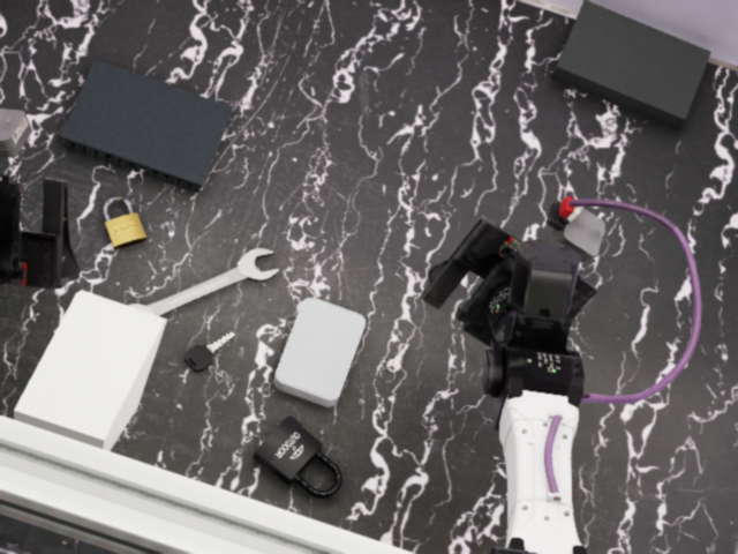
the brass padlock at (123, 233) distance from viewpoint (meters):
2.25
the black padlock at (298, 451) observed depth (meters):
2.16
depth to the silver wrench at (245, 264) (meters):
2.26
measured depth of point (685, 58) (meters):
2.43
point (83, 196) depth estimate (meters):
2.28
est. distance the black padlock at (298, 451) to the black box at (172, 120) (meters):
0.40
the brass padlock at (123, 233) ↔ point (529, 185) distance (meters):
0.45
